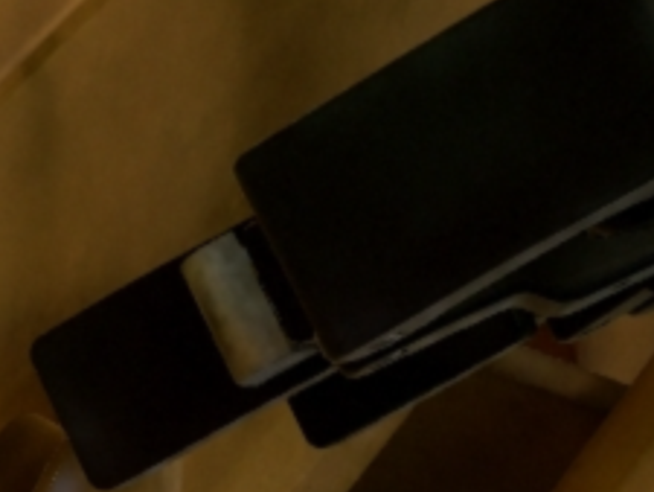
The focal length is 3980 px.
Seen from the camera, the surface at <361, 359> lies at a depth of 486 mm.
The distance from the camera to the surface at <379, 374> comes out to 572 mm.
Along the camera's viewing axis, the surface at <376, 342> is 468 mm out.
The estimated depth of the surface at <370, 155> from the camera is 462 mm.
The distance from the camera to the surface at <143, 429> is 503 mm.
The image puts the surface at <481, 13> at a depth of 455 mm.
